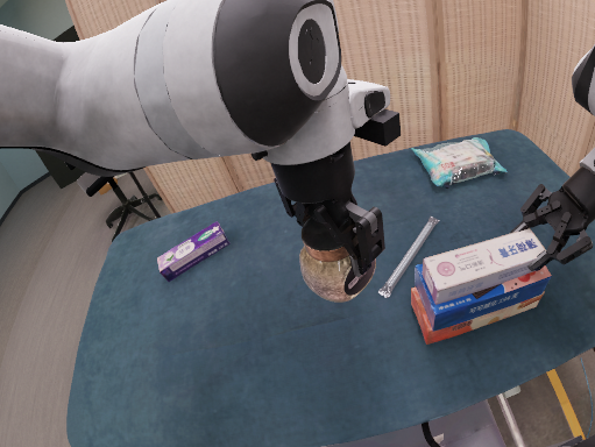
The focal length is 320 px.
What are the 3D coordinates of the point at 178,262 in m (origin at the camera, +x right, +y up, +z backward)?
(-0.290, -0.090, -0.741)

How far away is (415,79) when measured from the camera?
3.531 feet

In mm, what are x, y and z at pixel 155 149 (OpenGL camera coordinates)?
(-74, 38, -152)

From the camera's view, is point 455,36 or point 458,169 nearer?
point 458,169

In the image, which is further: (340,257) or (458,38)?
(458,38)

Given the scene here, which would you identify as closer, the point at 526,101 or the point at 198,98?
the point at 198,98

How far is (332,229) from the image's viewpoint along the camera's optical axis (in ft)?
1.03

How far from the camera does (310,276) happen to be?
0.37 m

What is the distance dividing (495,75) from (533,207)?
1.05 metres

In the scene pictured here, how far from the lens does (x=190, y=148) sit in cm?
14.8

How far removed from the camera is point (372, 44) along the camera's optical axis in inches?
40.48

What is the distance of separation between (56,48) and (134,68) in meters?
0.07

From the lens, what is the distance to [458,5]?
871 millimetres

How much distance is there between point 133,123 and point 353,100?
0.17 meters

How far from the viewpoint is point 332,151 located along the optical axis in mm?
246

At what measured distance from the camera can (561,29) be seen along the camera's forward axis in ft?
2.59

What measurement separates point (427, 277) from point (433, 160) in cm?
43.9
